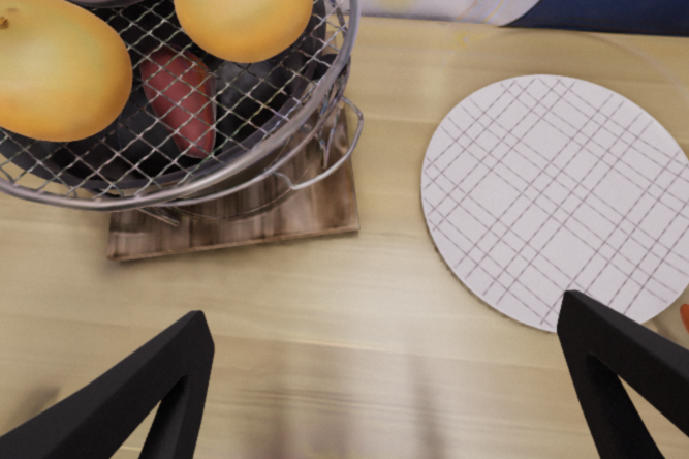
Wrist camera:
Operator: For a straight-on approach to the spot at (43, 87), what lateral and vertical repositioning does the gripper need first?
Robot: 14.6cm to the left, then 2.8cm up
Operator: gripper pushed 6.1cm where it points... still short of the orange at (26, 46)?
Robot: Yes
Operator: Test item: indicate whether the white plate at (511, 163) is located left or right of the gripper.
Robot: Right
Operator: I'm the arm. In my wrist camera, how far is the orange at (26, 46) above or below where I'm pointing?
Robot: 4.5cm up
Operator: What's the distance to the round wire grill at (193, 183) from the camera position?
Robot: 21.4cm
Operator: What's the approach distance from the fingertips to the small black grill stove at (257, 170)?
Robot: 22.8cm
Operator: For the orange at (26, 46), what's the left/right correction for the gripper?
Robot: 15.1cm to the left
